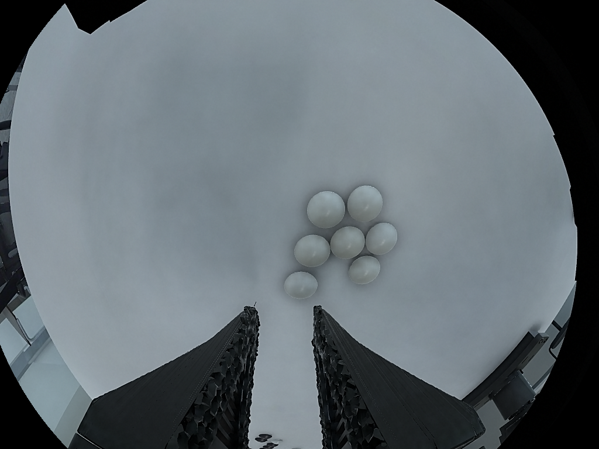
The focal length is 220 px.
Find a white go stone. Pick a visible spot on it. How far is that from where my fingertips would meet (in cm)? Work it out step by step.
Where the fingertips would meet: pixel (285, 318), depth ≈ 9.3 cm
White go stone: pixel (300, 287), depth ≈ 10.7 cm
Ahead = object depth - fingertip depth = 10.7 - 9.3 = 1.4 cm
Right of the fingertips ≈ 0.7 cm
Down from the fingertips ≈ -1.1 cm
Total distance = √(ahead² + right² + down²) = √(1.4² + 0.7² + (-1.1)²) = 1.9 cm
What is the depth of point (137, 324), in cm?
12.5
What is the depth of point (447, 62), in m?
0.075
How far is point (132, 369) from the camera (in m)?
0.150
